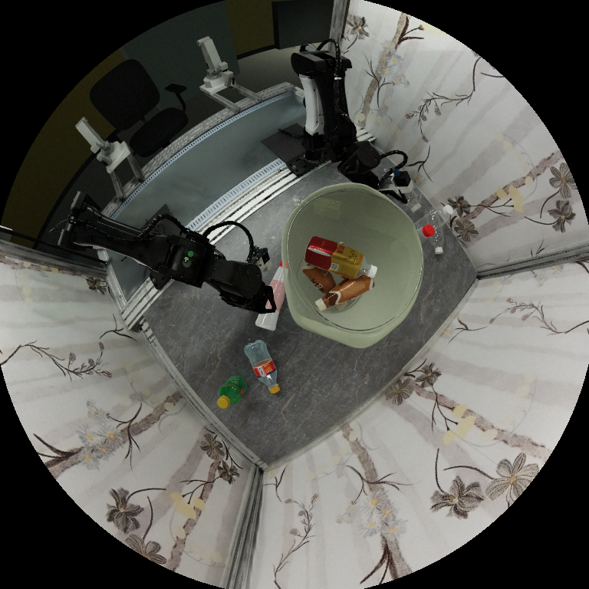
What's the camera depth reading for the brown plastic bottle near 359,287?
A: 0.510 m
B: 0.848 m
A
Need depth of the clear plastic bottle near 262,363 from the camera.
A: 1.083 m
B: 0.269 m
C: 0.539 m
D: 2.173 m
C
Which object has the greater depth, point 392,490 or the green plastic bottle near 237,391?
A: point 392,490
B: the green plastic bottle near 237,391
B
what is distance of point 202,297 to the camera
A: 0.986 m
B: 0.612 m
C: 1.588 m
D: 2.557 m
B
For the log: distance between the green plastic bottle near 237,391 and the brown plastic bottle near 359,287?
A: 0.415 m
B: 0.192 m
A
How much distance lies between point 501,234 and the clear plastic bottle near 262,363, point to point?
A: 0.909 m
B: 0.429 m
A
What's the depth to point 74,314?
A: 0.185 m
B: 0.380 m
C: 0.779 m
B
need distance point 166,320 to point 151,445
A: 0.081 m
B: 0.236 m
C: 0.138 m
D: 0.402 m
D
